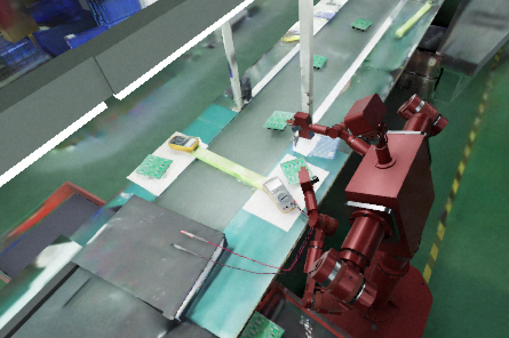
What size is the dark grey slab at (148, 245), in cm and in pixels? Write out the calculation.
Real size ≈ 36.5 cm
Edges: (125, 289), (169, 209)
Size in pixels = sqrt((169 - 125)^2 + (289 - 209)^2) = 91 px
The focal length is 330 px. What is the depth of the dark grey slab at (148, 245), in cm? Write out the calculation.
Distance = focal length * real size / size in pixels = 330 * 36.5 / 91 = 132.4 cm
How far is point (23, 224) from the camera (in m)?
1.779
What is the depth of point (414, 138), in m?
1.079
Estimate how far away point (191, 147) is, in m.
1.720
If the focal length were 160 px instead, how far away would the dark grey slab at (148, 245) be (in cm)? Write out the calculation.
Distance = focal length * real size / size in pixels = 160 * 36.5 / 91 = 64.2 cm
